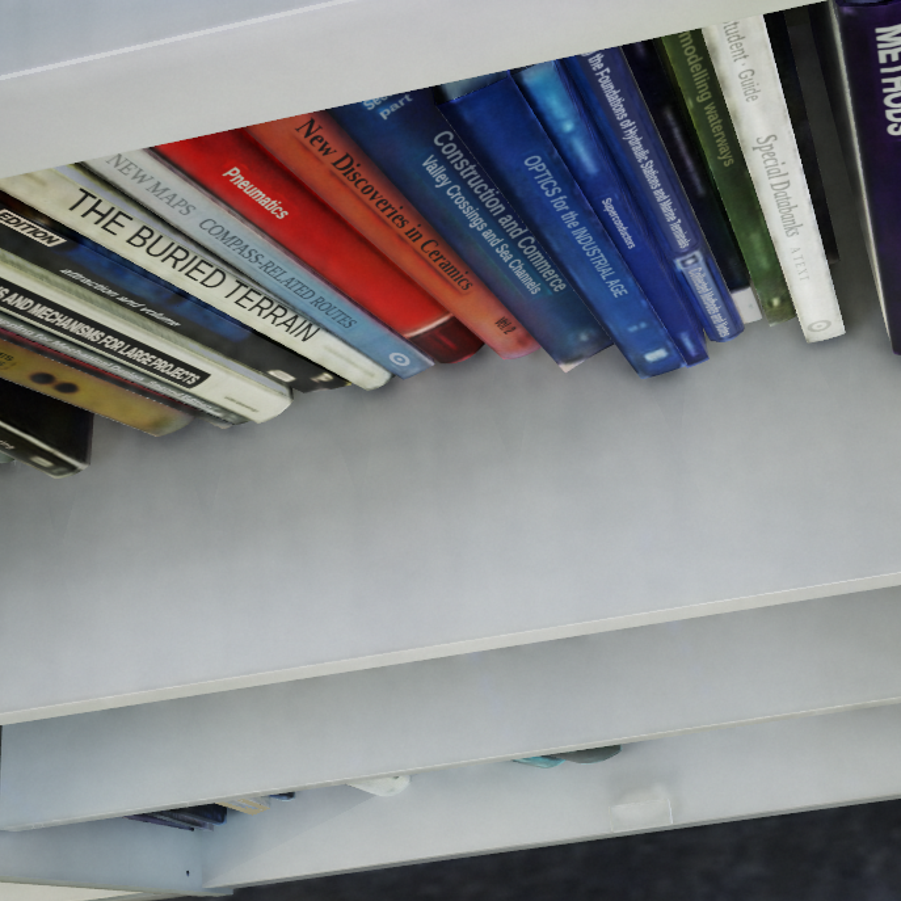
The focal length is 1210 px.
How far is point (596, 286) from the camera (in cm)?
49.8
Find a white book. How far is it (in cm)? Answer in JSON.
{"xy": [741, 40], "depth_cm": 37.6}
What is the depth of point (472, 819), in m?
1.248
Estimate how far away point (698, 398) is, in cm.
57.9
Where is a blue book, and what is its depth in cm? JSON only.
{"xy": [563, 213], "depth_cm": 44.6}
